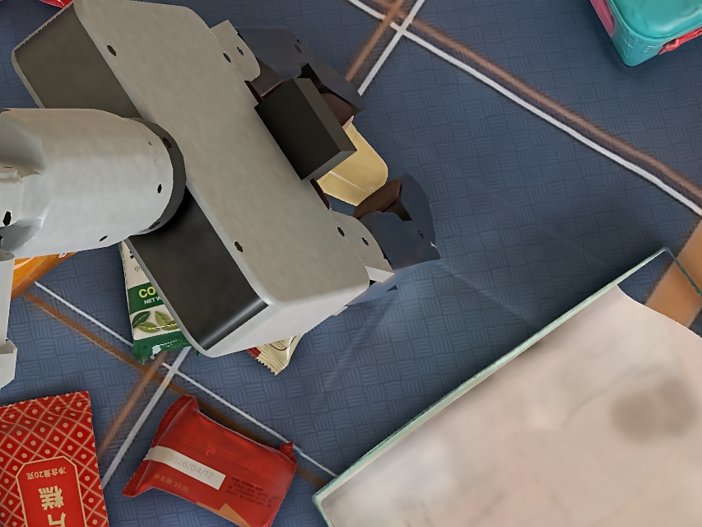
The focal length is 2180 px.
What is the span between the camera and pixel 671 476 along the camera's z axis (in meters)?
1.16

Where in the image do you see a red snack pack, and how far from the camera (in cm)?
(230,484), 114.6 cm

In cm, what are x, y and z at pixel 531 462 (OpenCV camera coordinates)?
(9.6, 10.6, 116.3)

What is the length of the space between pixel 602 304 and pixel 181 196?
1.227 feet

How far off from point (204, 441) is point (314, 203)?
8.73 inches

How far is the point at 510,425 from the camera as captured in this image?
116.6cm

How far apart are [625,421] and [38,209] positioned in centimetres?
49.9

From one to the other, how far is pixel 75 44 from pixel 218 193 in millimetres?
84

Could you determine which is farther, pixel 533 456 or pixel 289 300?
pixel 533 456

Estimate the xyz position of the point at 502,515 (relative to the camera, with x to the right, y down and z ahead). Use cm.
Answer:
(8.1, 13.4, 115.9)

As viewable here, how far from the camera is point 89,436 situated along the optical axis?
1.16m

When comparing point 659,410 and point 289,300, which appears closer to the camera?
point 289,300

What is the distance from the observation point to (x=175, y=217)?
87.0 cm

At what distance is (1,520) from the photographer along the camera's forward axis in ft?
3.79

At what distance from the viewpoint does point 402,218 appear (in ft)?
3.58

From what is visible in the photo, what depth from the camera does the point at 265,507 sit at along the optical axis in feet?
3.76

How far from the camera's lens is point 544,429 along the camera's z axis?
1.17 m
